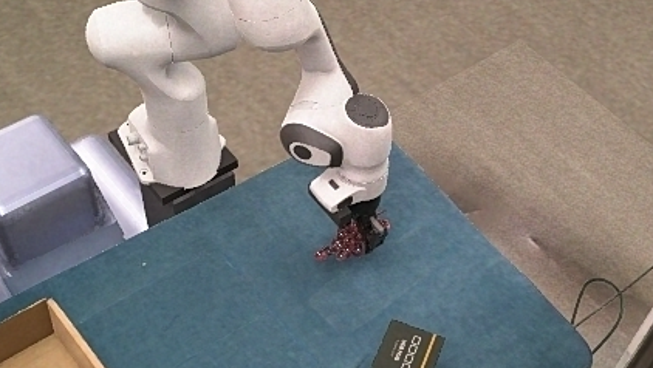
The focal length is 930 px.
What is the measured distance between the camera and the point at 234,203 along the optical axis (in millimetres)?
1813

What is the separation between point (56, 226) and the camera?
1.851 m

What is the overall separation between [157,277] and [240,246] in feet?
0.531

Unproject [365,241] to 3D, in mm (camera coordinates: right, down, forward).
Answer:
(71, 104, 1658)

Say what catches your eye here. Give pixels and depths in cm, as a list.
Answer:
- black box [413, 353]: 147.9 cm
- red grapes [344, 238]: 169.2 cm

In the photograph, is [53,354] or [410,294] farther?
[410,294]

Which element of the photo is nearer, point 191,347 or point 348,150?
point 348,150

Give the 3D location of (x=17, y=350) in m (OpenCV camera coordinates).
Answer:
(-0.513, 0.278, 1.582)

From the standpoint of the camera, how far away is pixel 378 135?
1.451 meters

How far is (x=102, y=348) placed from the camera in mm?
1602

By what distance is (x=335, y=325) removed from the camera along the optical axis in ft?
5.399

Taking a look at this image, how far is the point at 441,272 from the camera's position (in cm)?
172.6

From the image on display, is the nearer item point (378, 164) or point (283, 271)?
point (378, 164)

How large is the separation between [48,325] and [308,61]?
62.2cm

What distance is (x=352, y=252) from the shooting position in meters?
1.688

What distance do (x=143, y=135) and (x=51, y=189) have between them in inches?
7.82

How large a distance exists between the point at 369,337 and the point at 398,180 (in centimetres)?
37.2

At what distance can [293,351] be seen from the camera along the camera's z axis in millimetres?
1609
